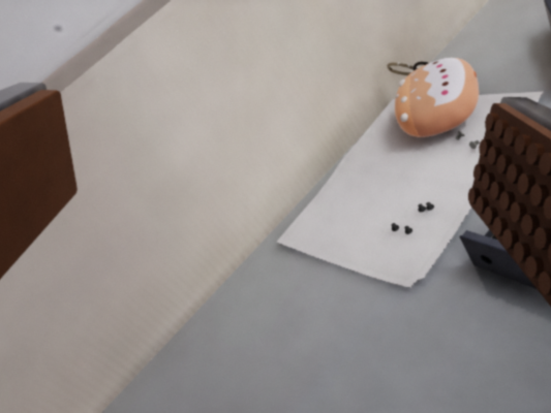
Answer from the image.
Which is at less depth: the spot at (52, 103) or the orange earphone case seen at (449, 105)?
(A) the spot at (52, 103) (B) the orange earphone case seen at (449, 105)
A
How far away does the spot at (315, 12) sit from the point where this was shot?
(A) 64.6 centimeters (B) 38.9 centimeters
B
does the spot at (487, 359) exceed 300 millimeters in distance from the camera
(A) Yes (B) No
B
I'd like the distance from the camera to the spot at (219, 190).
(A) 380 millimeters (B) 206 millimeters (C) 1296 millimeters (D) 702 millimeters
A
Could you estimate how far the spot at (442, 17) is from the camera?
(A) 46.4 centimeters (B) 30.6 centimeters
A
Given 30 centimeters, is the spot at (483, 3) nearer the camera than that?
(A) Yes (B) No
B
